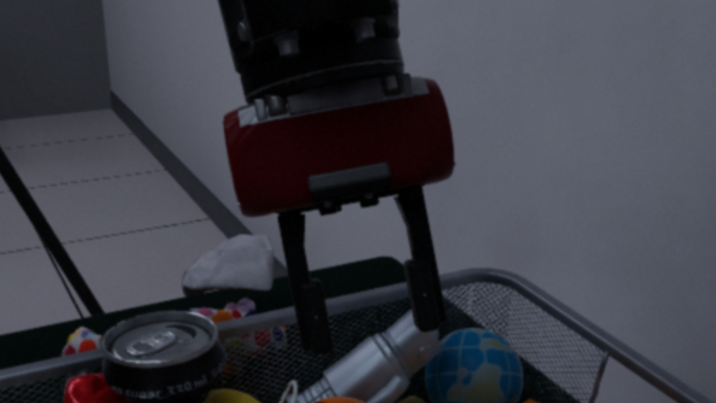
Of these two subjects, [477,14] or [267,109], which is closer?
[267,109]

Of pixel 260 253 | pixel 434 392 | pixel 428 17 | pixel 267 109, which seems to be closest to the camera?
pixel 267 109

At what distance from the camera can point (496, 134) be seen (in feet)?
3.935

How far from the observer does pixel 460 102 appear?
127.6 centimetres

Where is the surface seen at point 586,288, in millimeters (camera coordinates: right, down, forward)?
(316, 121, 1070)

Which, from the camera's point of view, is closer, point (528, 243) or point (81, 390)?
point (81, 390)

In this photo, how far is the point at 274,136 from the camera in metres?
0.344

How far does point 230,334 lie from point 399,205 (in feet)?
0.426

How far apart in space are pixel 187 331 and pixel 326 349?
76 millimetres

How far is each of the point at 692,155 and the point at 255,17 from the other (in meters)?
0.702

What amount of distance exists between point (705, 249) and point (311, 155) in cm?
68.2

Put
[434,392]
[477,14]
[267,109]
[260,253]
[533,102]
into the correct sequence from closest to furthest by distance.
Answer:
[267,109]
[434,392]
[260,253]
[533,102]
[477,14]

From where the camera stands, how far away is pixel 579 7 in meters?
0.999

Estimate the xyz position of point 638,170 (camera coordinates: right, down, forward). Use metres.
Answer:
(0.347, -0.038, 0.951)

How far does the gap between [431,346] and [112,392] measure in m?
0.169

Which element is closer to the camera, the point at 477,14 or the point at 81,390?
the point at 81,390

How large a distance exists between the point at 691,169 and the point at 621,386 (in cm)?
32.7

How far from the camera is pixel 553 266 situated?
112.6 centimetres

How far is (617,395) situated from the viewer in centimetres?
104.7

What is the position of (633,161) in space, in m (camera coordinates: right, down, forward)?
(0.342, -0.050, 0.957)

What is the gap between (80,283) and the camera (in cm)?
129.3

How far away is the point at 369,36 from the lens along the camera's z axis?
1.039 feet

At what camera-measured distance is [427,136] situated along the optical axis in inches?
13.85
